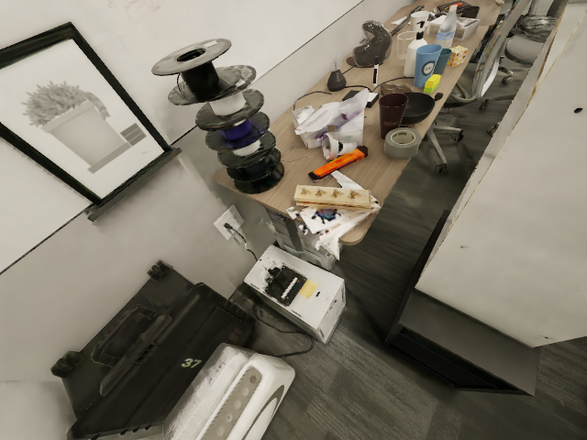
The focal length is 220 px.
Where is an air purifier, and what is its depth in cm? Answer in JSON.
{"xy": [217, 392], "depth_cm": 70.4}
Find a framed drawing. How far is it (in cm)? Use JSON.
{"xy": [94, 121], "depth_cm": 56.0}
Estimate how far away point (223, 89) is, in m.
0.536
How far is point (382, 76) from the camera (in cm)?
111.5
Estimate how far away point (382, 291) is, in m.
1.210
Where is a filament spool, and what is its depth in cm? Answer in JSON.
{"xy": [185, 93], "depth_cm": 57.2}
